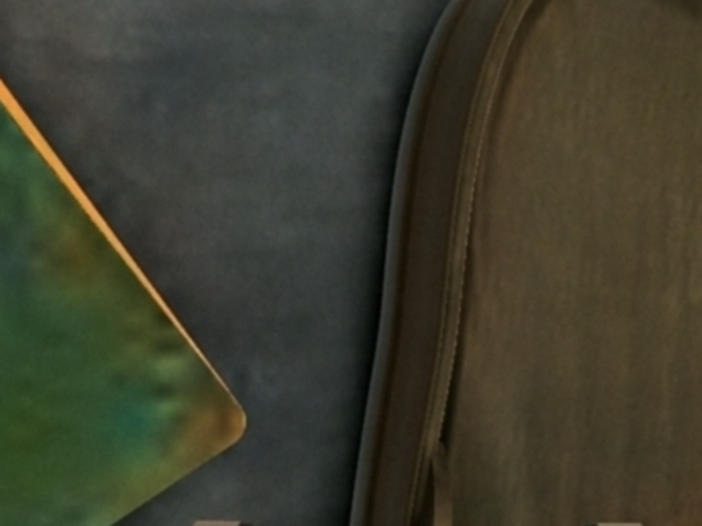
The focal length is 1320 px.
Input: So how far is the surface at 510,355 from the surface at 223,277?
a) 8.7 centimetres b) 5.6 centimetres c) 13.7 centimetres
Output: b
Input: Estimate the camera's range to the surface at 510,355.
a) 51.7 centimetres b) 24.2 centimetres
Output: b
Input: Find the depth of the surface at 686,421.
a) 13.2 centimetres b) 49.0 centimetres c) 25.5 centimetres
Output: c
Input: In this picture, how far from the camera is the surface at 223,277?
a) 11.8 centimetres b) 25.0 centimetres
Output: b
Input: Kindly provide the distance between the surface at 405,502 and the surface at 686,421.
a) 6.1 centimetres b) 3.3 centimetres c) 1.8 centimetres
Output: a
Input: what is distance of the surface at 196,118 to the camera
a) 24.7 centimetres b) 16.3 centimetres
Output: a
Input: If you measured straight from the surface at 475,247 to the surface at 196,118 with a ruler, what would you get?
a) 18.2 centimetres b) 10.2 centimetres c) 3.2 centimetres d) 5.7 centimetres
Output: d
